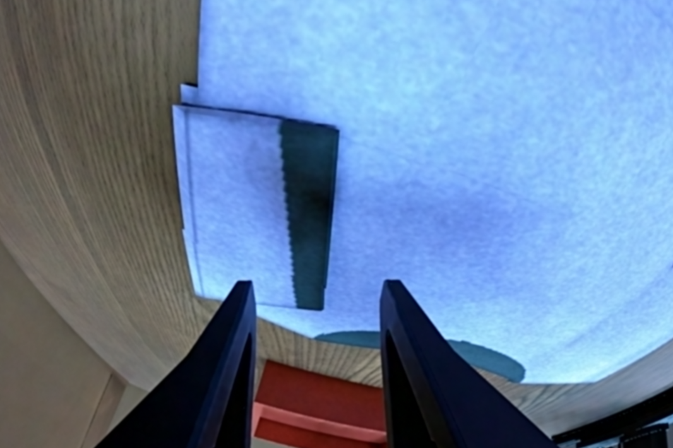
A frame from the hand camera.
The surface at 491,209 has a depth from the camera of 11 cm.
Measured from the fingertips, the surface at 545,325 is 14 cm away.
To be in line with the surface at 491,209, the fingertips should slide 6 cm right.
